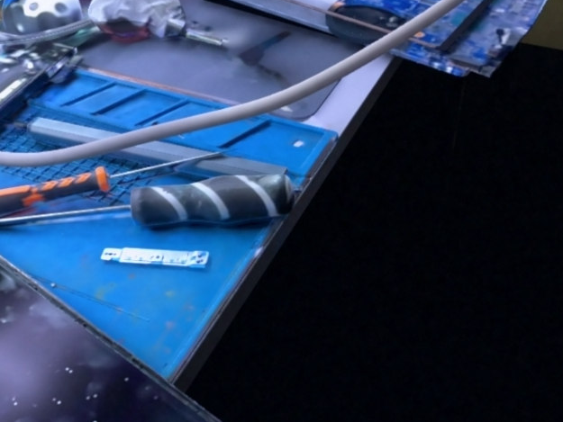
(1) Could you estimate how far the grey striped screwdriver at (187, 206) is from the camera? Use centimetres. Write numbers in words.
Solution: thirty-nine centimetres
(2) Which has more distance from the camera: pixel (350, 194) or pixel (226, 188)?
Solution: pixel (350, 194)
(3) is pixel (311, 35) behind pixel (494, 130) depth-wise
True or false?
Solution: false
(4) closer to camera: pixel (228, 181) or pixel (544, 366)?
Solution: pixel (228, 181)
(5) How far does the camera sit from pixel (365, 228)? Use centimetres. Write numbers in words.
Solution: one hundred thirty-one centimetres
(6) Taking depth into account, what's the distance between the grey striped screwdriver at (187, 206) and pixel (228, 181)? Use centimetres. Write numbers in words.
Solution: three centimetres
